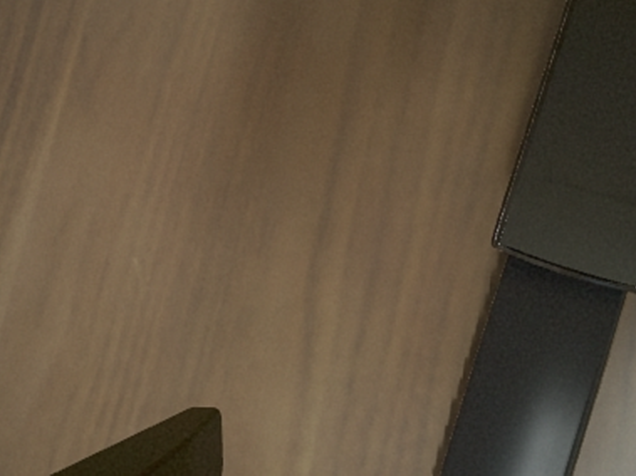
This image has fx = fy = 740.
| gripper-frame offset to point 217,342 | left: 0.07m, down: 0.03m, forward: 0.12m |
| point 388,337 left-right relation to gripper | left |
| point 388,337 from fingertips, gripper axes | left: 0.02m, down: 0.03m, forward: 0.11m |
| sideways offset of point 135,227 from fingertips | left: 0.10m |
